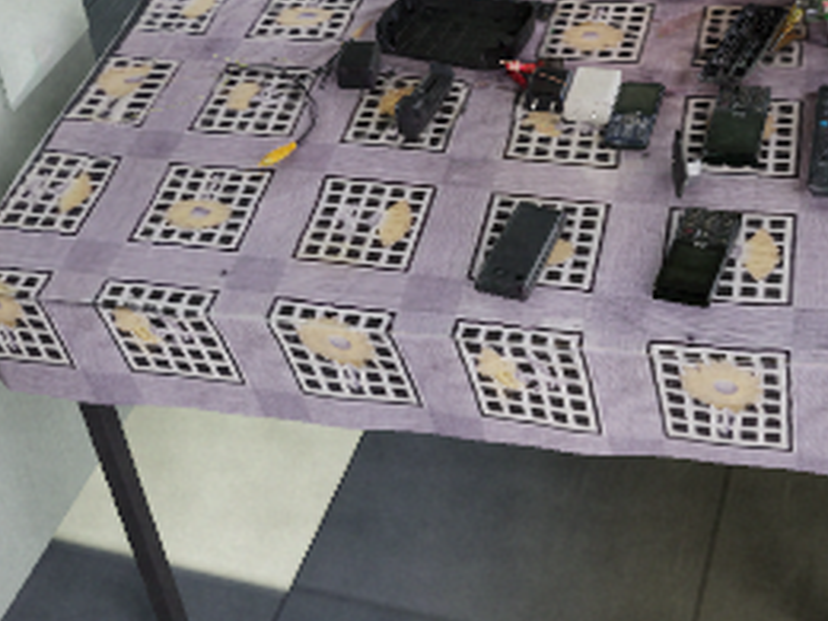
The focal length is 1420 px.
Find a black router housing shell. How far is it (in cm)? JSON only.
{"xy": [488, 27], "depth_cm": 173.8}
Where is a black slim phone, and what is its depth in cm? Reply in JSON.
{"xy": [527, 259], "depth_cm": 138.9}
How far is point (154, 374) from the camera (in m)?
1.487
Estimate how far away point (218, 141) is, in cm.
161.8
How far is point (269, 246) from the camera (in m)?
1.470
